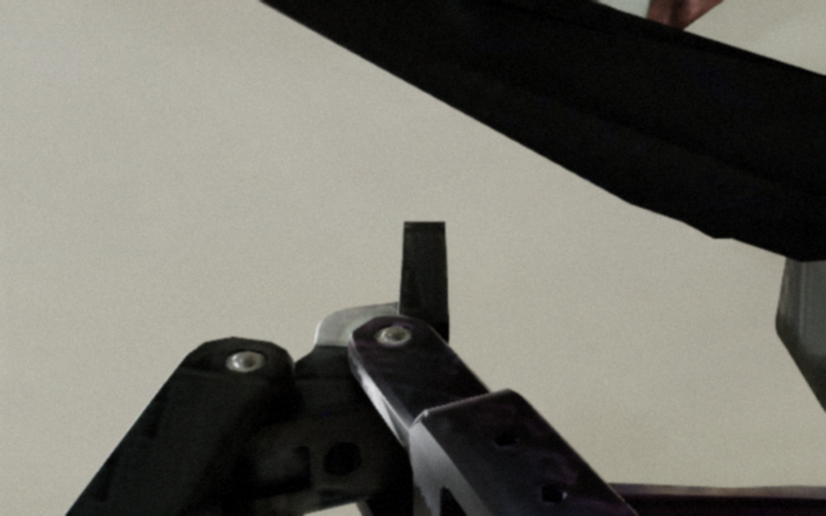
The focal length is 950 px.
> Which way, up or down in its own camera frame, should the end effector shift to point directly at point (172, 367)?
Down.
> Checking alignment with point (58, 52): does the arm go left or right?
Left.
> In order to align with point (692, 400), should the arm translate left or right?
Right.
> sideways move needed to align with point (172, 367)?
Left 16.6cm.
> Given the gripper's current pointing direction, how far ahead of the fingertips is point (58, 52)?
15.3cm.
